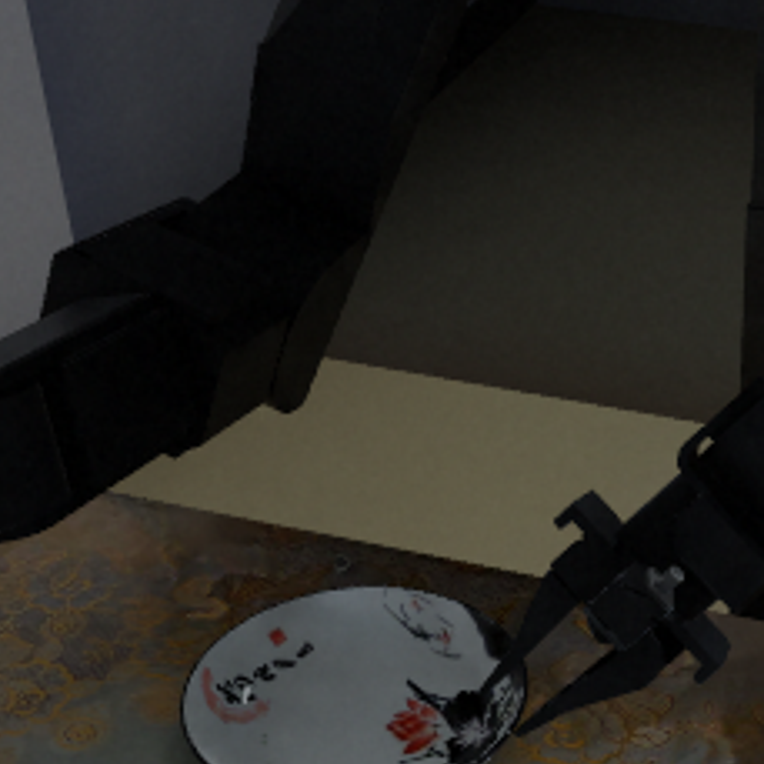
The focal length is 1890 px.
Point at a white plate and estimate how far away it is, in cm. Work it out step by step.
Location: (345, 738)
Opposite edges: (180, 702), (527, 702)
Size in the image = 527 - 180 = 347 px
True size ≈ 18.3 cm
Depth = focal length * true size / size in the image = 1890 * 18.3 / 347 = 99.7 cm
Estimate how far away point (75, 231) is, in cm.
257.0
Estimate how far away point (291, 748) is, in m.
1.005
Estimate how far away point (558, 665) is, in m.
1.075
